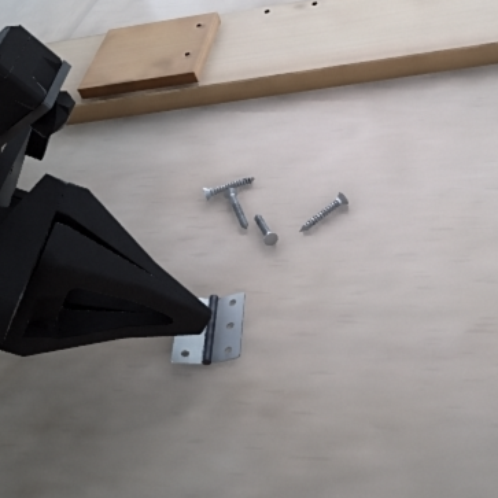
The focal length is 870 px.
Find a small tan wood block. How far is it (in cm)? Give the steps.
Location: (188, 39)
Edges: (89, 66), (212, 46)
Span in pixels = √((212 - 89)² + (66 - 46)²) = 125 px
True span ≈ 8.1 cm
Distance = focal length · true span / span in pixels = 870 · 8.1 / 125 = 56.4 cm
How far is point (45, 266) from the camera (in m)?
0.323
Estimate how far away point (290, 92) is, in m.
0.521
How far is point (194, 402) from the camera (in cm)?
37.1
